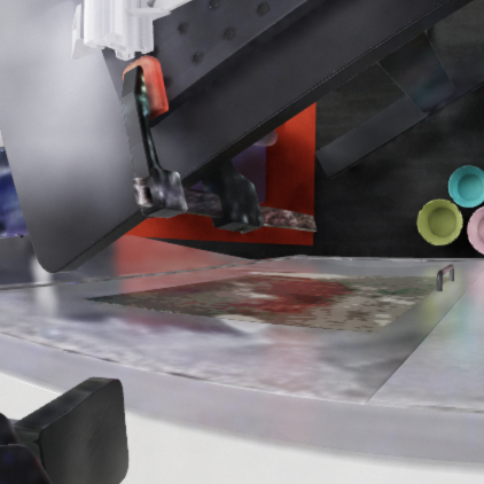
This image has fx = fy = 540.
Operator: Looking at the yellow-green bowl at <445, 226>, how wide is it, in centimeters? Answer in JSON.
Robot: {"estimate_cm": 9.7}
